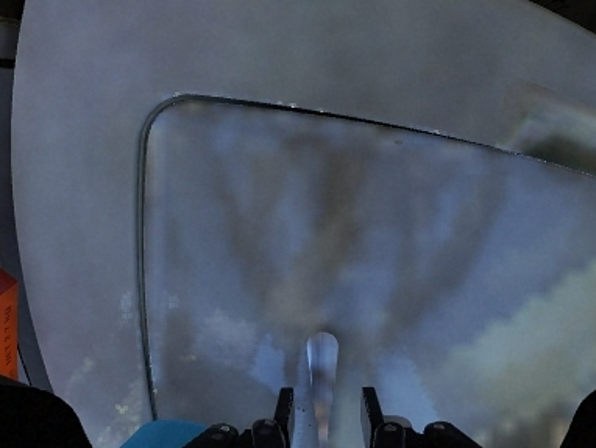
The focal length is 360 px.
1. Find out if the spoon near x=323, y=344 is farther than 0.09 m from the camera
Yes.
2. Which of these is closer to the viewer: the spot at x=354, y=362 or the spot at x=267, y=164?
The spot at x=267, y=164.
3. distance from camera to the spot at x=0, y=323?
0.160 m.
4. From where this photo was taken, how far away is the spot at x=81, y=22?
0.128 m.
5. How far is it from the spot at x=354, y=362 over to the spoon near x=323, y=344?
0.022 m.
